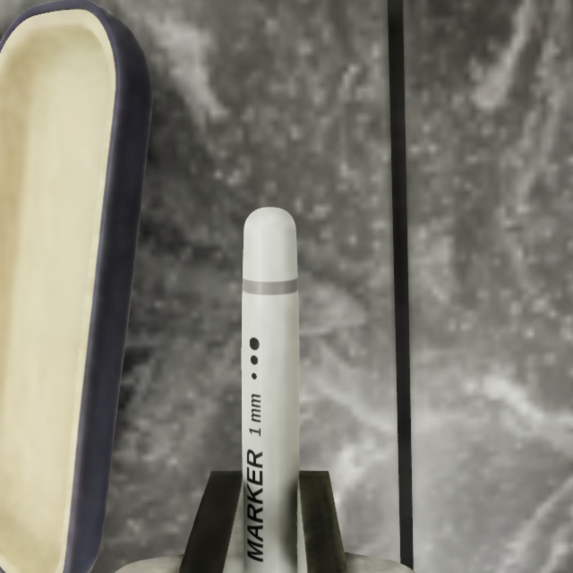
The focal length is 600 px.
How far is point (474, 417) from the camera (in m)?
0.199
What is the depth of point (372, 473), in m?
0.200
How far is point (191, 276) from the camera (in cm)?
18.6
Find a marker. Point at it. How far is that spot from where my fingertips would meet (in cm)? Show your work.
Where the fingertips would meet: at (270, 513), depth ≈ 12.7 cm
Marker: at (279, 483), depth ≈ 11.9 cm
Ahead = object depth − fingertip depth = 11.9 − 12.7 = -0.8 cm
Right of the fingertips ≈ 0.2 cm
Down from the fingertips ≈ -0.9 cm
Total distance = √(ahead² + right² + down²) = √((-0.8)² + 0.2² + (-0.9)²) = 1.2 cm
